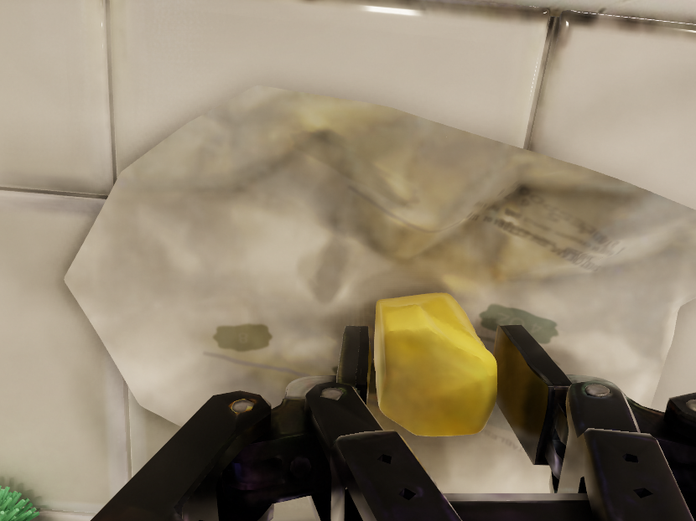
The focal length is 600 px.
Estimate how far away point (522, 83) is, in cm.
15.5
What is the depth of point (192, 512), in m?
0.10
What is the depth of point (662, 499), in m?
0.09
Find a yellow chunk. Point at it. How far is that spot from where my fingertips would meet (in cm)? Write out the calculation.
Where the fingertips would meet: pixel (429, 354), depth ≈ 17.1 cm
Yellow chunk: pixel (434, 388), depth ≈ 15.2 cm
Forward = object depth - fingertip depth = 15.2 - 17.1 = -1.9 cm
Right of the fingertips ≈ -0.2 cm
Down from the fingertips ≈ 0.7 cm
Straight-line distance = √(forward² + right² + down²) = √((-1.9)² + (-0.2)² + 0.7²) = 2.0 cm
